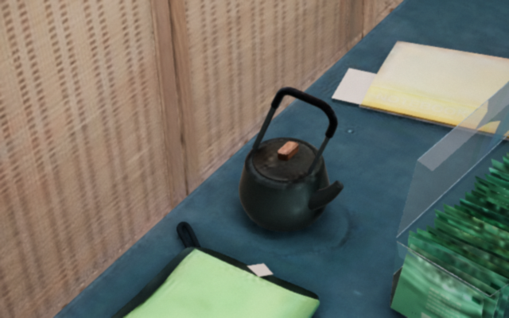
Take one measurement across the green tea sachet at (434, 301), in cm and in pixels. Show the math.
Actual size ≈ 5.3 cm
Edges: (403, 283), (453, 312)
Size in pixels = √((453 − 403)² + (312 − 283)²) = 58 px
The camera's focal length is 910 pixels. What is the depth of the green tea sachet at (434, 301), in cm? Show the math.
Distance from the camera = focal length × actual size / size in pixels = 910 × 5.3 / 58 = 83.2 cm
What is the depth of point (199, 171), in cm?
156.9
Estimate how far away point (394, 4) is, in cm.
177.6
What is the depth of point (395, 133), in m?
1.05
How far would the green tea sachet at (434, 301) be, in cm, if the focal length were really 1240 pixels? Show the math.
Distance from the camera = focal length × actual size / size in pixels = 1240 × 5.3 / 58 = 113.3 cm
